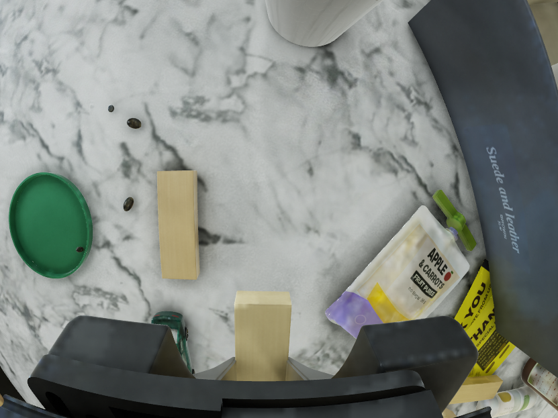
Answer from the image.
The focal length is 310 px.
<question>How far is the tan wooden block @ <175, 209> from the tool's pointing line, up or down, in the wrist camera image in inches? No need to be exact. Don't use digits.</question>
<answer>two inches up</answer>
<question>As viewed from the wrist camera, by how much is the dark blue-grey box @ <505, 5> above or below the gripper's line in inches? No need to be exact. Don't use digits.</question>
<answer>seven inches up</answer>
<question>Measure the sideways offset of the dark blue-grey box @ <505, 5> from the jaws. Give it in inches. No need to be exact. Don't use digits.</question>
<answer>five inches right</answer>
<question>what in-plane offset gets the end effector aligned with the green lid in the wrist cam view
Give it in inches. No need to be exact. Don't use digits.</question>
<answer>seven inches left, two inches up</answer>
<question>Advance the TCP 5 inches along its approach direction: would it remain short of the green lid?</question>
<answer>nope</answer>
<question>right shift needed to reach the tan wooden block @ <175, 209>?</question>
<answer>nope</answer>
